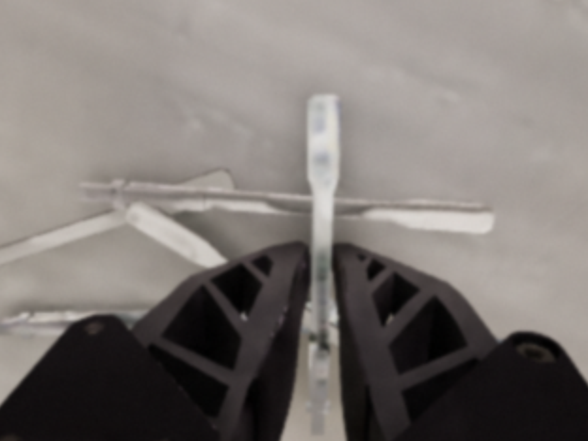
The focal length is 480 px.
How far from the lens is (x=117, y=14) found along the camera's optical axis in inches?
4.32

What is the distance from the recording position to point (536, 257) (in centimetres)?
12.5

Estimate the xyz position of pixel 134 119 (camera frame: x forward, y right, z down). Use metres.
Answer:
(0.119, -0.039, -0.025)

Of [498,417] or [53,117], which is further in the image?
[53,117]

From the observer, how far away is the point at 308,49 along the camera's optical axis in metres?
0.11

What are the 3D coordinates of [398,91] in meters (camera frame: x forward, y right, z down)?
(0.111, 0.025, -0.030)

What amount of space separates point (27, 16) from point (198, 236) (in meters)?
0.06

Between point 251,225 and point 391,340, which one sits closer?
point 391,340

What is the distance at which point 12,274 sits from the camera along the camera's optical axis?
140 mm

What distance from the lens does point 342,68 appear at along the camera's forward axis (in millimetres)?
110

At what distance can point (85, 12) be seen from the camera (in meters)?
0.11

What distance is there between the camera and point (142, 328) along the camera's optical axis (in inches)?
3.11

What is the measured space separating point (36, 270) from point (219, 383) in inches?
3.71

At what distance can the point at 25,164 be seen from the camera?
0.415 ft

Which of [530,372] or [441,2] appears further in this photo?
[441,2]

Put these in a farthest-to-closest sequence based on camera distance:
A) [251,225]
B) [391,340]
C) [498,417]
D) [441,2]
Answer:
1. [251,225]
2. [441,2]
3. [391,340]
4. [498,417]

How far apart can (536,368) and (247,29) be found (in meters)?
0.09

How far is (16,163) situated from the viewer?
0.415 ft

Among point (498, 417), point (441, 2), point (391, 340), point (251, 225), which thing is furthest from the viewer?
point (251, 225)

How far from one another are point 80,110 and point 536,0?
0.357ft

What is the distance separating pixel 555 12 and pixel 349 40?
1.79 inches

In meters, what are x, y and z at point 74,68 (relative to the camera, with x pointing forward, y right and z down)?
(0.116, -0.052, -0.036)
